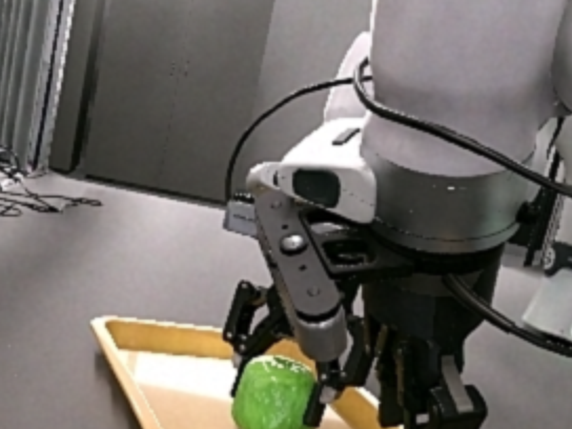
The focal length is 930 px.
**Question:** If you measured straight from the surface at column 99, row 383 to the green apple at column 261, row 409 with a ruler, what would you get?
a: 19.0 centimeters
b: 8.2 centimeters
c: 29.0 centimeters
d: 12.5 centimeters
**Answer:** a

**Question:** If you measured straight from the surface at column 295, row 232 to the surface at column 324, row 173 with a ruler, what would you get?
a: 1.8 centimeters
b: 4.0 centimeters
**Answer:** b

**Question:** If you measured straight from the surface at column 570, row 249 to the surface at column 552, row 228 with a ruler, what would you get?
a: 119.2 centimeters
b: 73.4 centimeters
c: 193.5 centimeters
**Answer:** b

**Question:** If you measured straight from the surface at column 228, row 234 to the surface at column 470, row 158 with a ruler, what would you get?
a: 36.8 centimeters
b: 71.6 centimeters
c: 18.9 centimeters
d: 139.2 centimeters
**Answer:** d

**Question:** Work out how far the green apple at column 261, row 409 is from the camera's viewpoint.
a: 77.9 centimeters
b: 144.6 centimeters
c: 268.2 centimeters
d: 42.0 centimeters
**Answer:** a

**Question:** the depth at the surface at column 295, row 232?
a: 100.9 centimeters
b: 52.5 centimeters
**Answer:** b

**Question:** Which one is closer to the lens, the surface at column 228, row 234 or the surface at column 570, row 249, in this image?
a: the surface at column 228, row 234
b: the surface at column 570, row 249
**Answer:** b

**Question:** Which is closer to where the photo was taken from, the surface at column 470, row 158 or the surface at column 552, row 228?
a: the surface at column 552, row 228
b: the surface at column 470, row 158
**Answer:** b

